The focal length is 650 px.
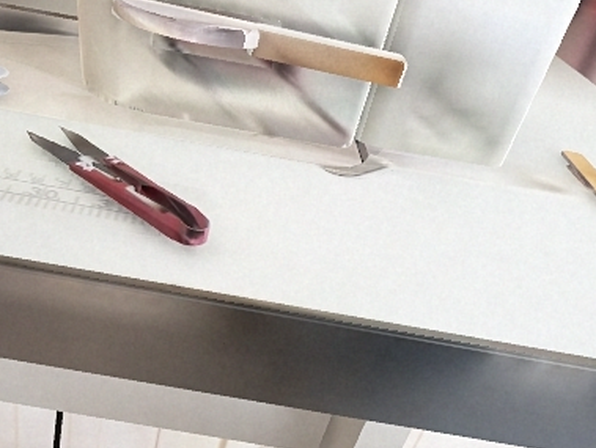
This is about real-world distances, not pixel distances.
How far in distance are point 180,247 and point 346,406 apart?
80 millimetres

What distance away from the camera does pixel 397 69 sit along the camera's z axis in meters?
0.307

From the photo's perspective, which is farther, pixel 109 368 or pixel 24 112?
pixel 24 112

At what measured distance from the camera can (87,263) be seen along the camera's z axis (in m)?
0.202

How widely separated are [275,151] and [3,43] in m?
0.183

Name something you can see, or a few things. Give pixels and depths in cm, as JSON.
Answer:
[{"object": "red handled thread snips", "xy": [137, 186], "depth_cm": 24.6}, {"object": "sewing machine lever", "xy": [288, 52], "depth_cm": 29.9}]

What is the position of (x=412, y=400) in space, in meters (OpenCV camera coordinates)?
(0.039, 0.060, 0.227)

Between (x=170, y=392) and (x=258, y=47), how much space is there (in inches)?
16.99

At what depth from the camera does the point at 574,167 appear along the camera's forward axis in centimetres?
38.5

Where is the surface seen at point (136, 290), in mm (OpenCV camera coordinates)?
(-51, 20, 200)

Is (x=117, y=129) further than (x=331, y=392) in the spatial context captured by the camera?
Yes

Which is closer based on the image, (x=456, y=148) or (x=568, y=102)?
(x=456, y=148)

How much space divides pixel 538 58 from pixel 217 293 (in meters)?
0.211

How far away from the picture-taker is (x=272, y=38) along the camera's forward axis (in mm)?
296

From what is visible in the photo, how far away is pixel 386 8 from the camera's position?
316mm

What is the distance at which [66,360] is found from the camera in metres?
0.211

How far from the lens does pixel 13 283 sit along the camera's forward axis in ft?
0.639

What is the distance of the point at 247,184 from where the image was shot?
0.920ft
